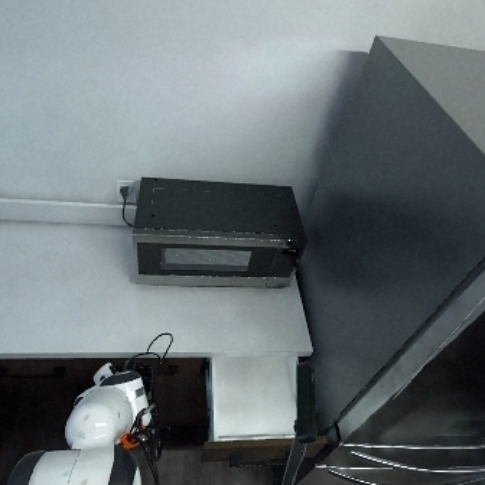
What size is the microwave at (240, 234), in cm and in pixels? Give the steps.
Real size ≈ 59.8 cm
Opposite edges: (132, 230), (305, 237)
Size in pixels = √((305 - 132)² + (237 - 230)²) = 173 px
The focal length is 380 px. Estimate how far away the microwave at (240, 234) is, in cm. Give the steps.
Distance from the camera = focal length · real size / size in pixels = 380 · 59.8 / 173 = 131.4 cm
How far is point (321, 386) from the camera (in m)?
1.301
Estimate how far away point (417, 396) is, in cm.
87.8
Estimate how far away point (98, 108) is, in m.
1.299
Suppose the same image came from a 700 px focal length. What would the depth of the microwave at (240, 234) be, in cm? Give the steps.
Distance from the camera = focal length · real size / size in pixels = 700 · 59.8 / 173 = 242.0 cm
